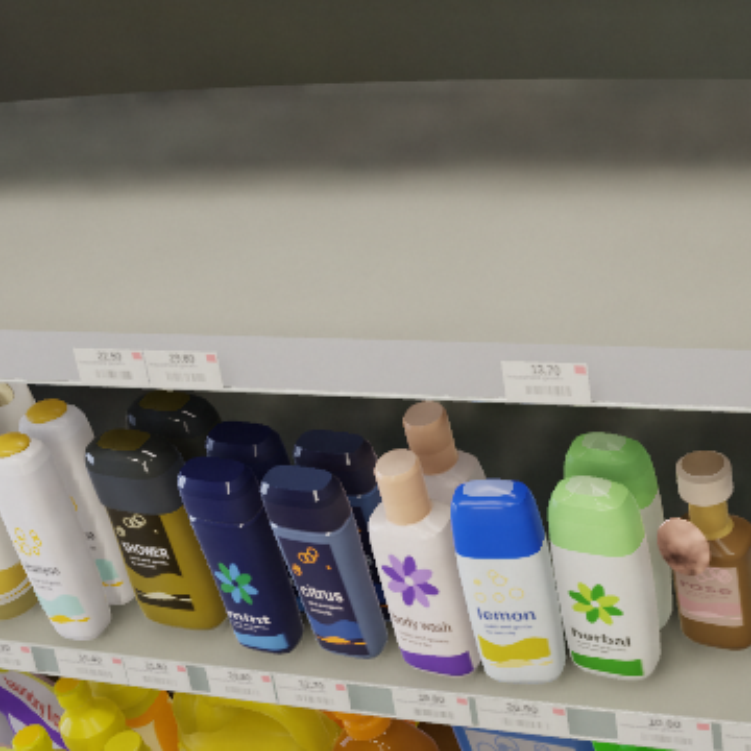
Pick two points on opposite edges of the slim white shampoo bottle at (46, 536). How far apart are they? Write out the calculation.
True span ~ 5.0 cm
Opposite edges: (16, 550), (80, 522)
Span in the image = sqrt((80 - 16)**2 + (550 - 522)**2) = 70 px
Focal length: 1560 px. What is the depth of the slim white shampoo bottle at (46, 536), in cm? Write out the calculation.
Depth = focal length * true span / span in the image = 1560 * 5.0 / 70 = 111.4 cm
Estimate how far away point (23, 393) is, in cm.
110.5
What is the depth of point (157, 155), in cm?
110.4
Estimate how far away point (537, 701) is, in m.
0.988
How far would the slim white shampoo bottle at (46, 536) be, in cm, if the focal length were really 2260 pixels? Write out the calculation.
Depth = focal length * true span / span in the image = 2260 * 5.0 / 70 = 161.4 cm
